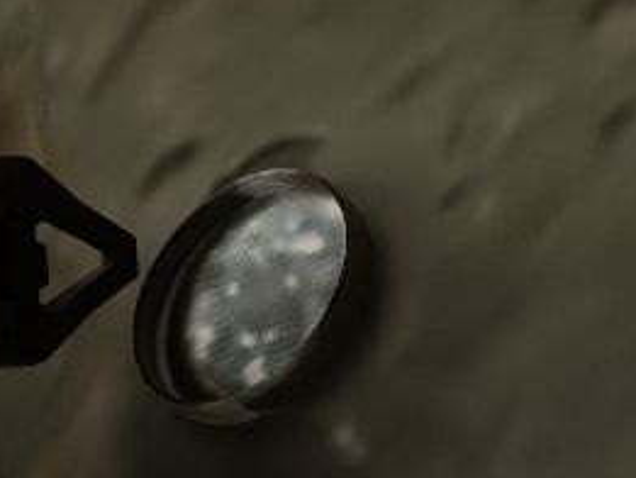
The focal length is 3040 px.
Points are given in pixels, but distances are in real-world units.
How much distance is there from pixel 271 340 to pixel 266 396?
2.6 centimetres

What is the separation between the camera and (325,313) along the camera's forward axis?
1007 millimetres

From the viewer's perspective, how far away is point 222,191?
107.1cm

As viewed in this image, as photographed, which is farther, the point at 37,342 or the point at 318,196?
the point at 318,196

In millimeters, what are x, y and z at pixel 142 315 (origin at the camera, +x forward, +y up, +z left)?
(1066, -27, 61)

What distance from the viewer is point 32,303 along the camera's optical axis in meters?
0.975

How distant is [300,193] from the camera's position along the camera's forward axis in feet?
3.482

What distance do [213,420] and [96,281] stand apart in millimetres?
62

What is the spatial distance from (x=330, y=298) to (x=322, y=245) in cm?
2.4

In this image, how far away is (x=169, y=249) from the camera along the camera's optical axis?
1.075 metres

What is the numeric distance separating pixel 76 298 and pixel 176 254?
0.260 feet

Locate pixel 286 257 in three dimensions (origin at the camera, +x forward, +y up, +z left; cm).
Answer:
(104.9, -0.6, 1.1)

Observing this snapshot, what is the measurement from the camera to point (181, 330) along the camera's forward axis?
106.2cm

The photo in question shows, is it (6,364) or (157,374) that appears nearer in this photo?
(6,364)

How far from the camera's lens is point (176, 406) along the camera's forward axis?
3.386 feet

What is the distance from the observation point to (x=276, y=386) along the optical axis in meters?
1.010

